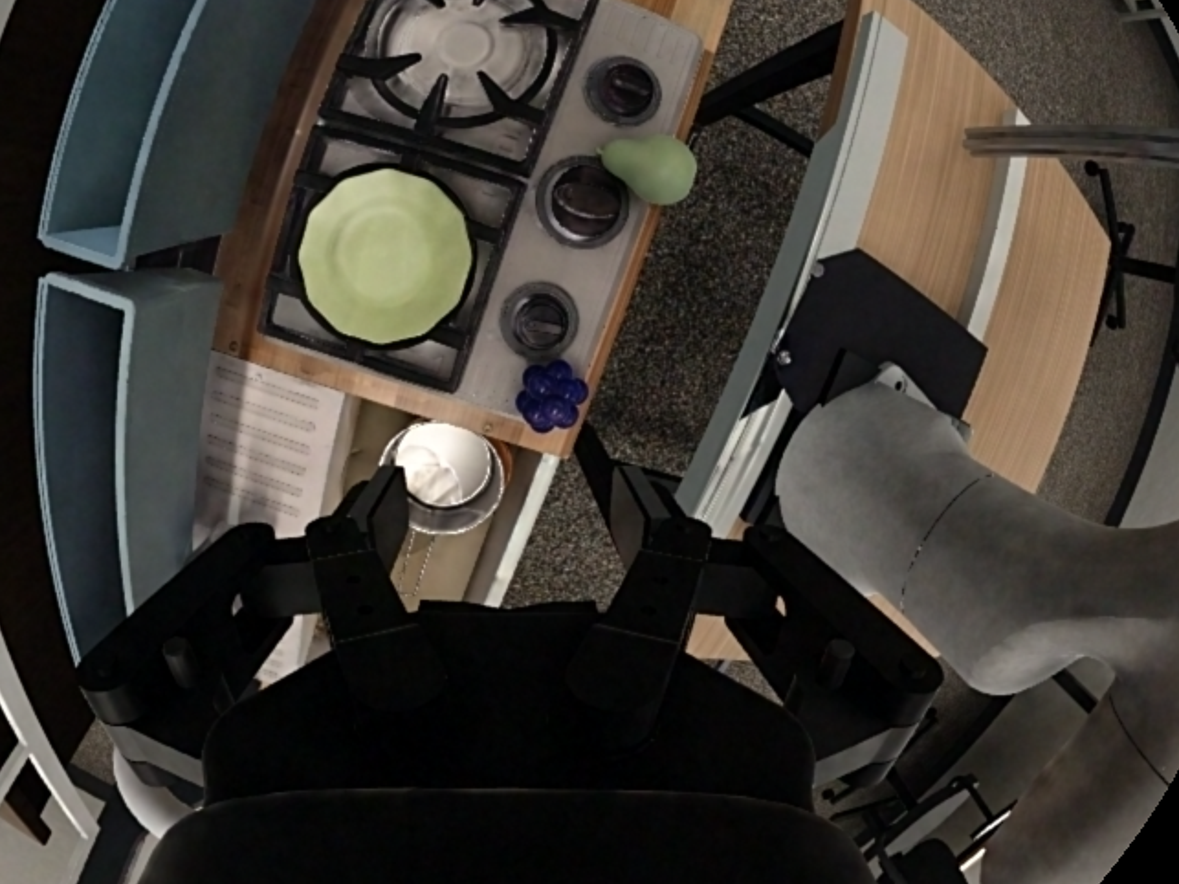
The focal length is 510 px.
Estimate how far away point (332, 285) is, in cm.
27.5
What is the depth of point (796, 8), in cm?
71.0
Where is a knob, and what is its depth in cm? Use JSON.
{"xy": [591, 193], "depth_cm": 27.6}
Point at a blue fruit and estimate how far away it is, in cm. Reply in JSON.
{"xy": [556, 386], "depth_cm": 30.6}
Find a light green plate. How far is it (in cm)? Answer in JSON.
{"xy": [415, 257], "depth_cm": 27.8}
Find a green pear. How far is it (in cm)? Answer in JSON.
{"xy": [666, 156], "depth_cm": 25.4}
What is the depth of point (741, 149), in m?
0.798
